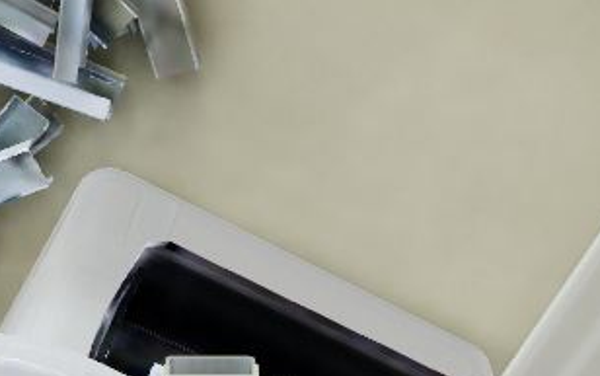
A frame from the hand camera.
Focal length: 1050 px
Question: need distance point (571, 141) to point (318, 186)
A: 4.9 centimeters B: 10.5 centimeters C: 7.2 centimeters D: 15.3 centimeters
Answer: C: 7.2 centimeters

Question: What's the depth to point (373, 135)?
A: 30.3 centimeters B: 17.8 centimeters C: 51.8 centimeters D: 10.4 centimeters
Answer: A: 30.3 centimeters

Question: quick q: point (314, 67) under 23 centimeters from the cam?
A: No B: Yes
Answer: A: No

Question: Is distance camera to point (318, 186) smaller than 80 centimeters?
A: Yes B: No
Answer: A: Yes

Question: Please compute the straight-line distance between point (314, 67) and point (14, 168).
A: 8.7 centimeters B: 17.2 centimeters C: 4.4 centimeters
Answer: A: 8.7 centimeters

